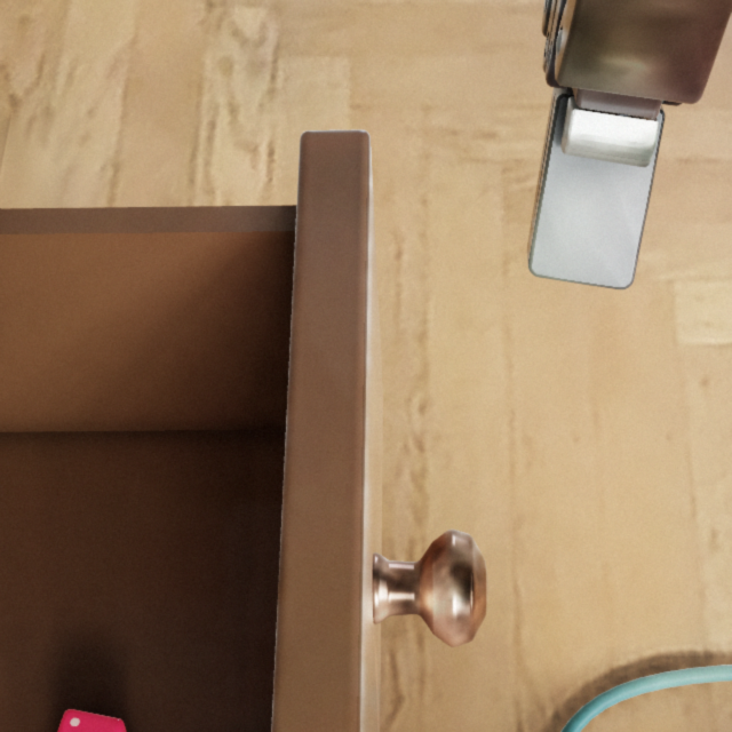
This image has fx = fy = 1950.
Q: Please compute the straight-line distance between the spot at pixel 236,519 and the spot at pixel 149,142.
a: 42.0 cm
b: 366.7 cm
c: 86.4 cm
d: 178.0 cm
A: c: 86.4 cm
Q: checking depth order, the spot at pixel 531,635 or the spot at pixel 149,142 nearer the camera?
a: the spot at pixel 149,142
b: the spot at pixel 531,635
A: b: the spot at pixel 531,635
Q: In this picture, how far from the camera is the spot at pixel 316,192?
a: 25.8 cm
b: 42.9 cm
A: b: 42.9 cm
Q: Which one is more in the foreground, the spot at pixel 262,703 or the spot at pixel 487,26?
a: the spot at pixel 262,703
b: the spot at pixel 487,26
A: a: the spot at pixel 262,703
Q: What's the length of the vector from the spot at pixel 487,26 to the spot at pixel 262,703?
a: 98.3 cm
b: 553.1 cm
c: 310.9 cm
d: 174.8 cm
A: a: 98.3 cm
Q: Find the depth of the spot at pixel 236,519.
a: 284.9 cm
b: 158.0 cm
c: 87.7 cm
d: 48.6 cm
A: d: 48.6 cm
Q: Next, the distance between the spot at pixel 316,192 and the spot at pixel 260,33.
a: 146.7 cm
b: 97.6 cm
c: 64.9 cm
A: b: 97.6 cm
